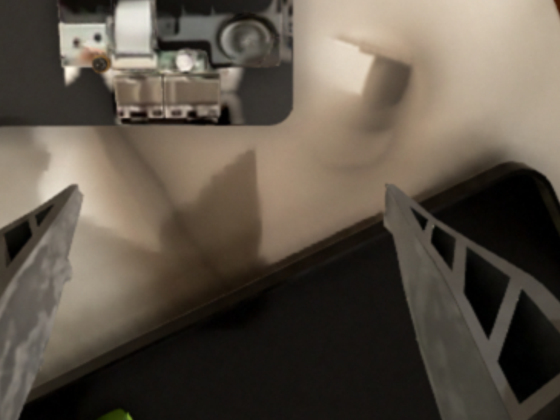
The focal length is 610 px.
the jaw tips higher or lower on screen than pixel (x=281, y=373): Higher.
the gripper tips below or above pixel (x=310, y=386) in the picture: Above.
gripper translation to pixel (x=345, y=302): 4.0 cm right, 8.2 cm down, 4.8 cm forward.
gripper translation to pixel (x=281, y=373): 1.7 cm right, 11.0 cm down, 3.9 cm forward.
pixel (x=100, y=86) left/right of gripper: Left.
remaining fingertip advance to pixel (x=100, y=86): 6.8 cm.
